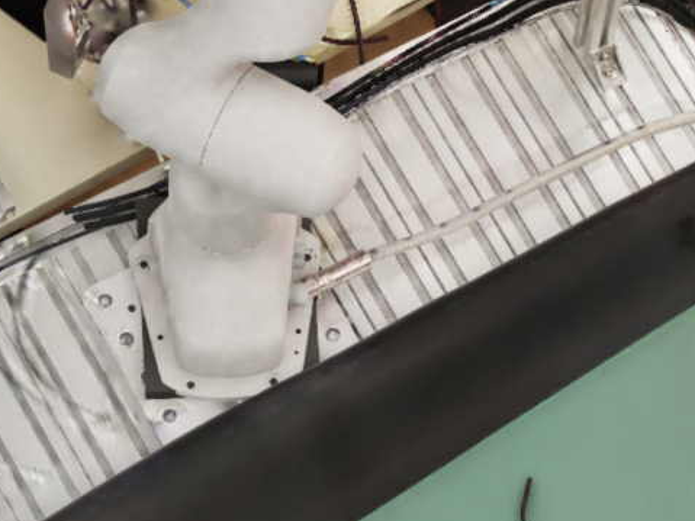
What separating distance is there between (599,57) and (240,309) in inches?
19.16

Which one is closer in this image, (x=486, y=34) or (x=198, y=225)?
(x=198, y=225)

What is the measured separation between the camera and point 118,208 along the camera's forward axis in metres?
4.45

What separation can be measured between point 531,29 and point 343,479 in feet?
1.72

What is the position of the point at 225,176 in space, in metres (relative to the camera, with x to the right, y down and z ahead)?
(-0.110, -0.076, 4.067)

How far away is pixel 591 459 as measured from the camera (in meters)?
4.38

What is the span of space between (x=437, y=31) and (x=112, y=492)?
603mm

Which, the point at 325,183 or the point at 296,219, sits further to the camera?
the point at 296,219

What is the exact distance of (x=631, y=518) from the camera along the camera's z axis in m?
4.36

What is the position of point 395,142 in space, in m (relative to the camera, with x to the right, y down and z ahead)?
(0.048, -0.117, 4.495)

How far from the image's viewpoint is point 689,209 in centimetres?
443.2

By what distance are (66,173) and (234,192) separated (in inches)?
17.62

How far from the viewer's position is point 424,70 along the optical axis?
4521mm

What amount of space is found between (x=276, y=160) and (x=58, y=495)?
49.2cm

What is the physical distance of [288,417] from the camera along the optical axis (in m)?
4.33

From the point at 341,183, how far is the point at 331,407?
0.35 meters

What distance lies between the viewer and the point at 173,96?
4.04m

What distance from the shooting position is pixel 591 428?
4.39 m

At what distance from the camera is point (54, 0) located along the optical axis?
4.40m

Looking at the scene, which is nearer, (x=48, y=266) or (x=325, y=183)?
(x=325, y=183)

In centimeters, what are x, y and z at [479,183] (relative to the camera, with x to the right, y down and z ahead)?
(13.1, -7.7, 448.2)
